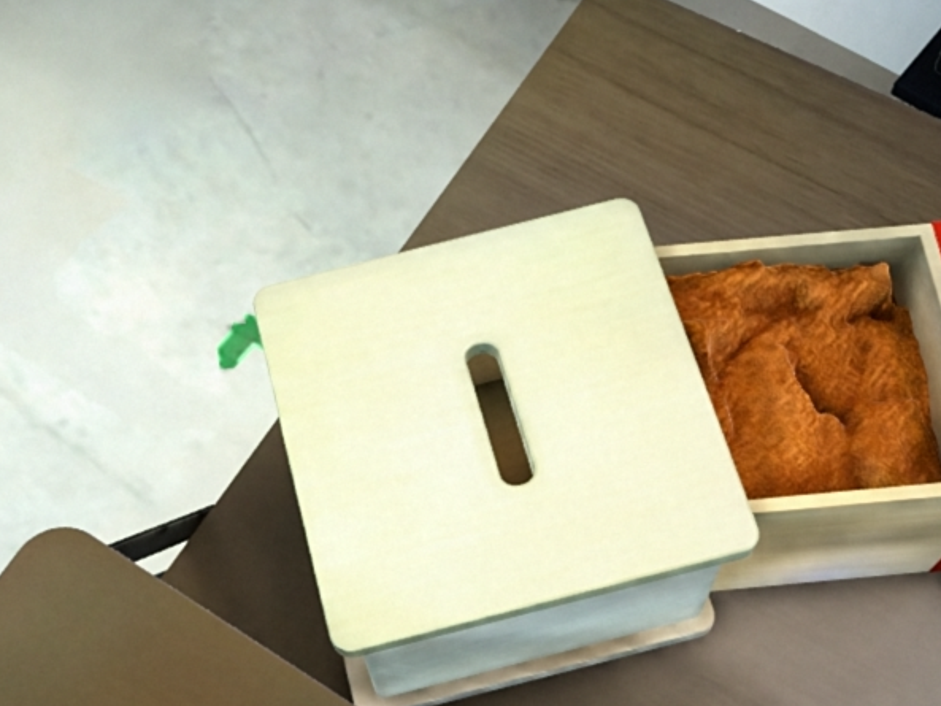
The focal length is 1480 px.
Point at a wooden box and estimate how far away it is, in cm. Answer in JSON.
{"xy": [519, 422], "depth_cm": 53.2}
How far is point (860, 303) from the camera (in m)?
0.583
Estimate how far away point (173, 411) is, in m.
1.459
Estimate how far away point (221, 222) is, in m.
1.548
